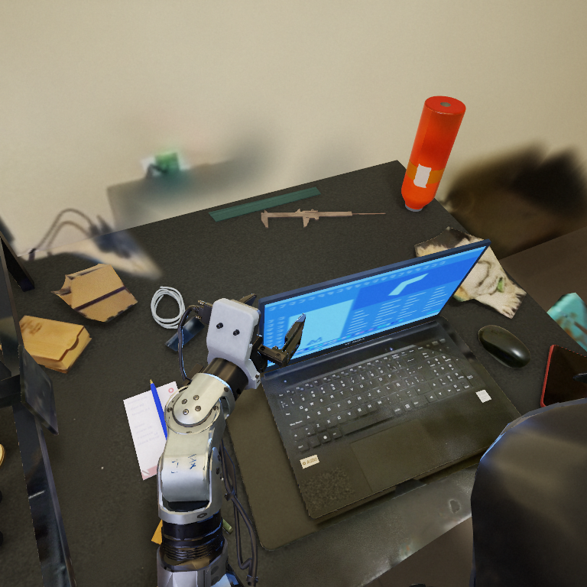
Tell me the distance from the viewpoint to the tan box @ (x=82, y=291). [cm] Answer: approximately 76.8cm
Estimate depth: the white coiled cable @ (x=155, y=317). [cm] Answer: approximately 77.1cm
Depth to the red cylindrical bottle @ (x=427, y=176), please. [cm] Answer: approximately 94.4cm
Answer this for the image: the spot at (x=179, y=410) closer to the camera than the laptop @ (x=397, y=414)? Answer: yes
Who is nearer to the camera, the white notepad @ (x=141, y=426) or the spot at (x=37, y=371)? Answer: the spot at (x=37, y=371)
